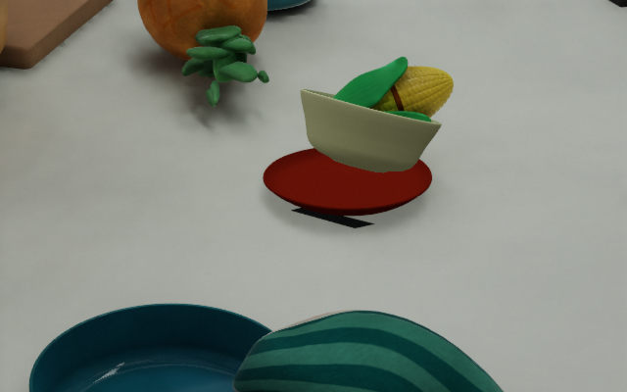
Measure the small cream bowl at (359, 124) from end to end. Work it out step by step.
Real span ≈ 6.8 cm
Edge pixels: (305, 120), (423, 151)
Span in the image = √((423 − 305)² + (151 − 120)²) = 122 px
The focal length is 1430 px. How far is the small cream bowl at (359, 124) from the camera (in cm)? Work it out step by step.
Depth = focal length × real span ÷ span in the image = 1430 × 6.8 ÷ 122 = 79.7 cm
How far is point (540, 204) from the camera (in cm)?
80.7
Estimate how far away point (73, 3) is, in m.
1.042
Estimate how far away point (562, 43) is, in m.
1.034
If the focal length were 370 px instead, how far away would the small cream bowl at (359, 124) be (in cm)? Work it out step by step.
Depth = focal length × real span ÷ span in the image = 370 × 6.8 ÷ 122 = 20.6 cm
